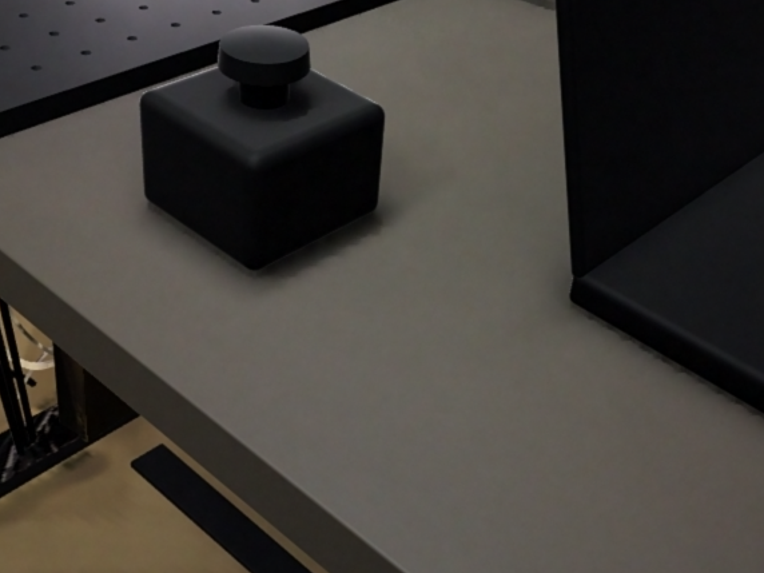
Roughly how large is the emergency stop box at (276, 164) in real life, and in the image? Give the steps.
Real span ≈ 9.7 cm
Edge pixels: (182, 78), (344, 226)
Span in the image = sqrt((344 - 182)^2 + (226 - 78)^2) = 219 px
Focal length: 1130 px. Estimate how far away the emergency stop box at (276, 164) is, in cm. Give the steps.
Distance = focal length * real span / span in the image = 1130 * 9.7 / 219 = 50.1 cm
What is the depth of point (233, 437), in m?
0.409
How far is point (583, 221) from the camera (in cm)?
47.3
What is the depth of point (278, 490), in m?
0.401
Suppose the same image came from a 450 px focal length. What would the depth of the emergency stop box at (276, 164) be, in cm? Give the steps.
Distance = focal length * real span / span in the image = 450 * 9.7 / 219 = 19.9 cm
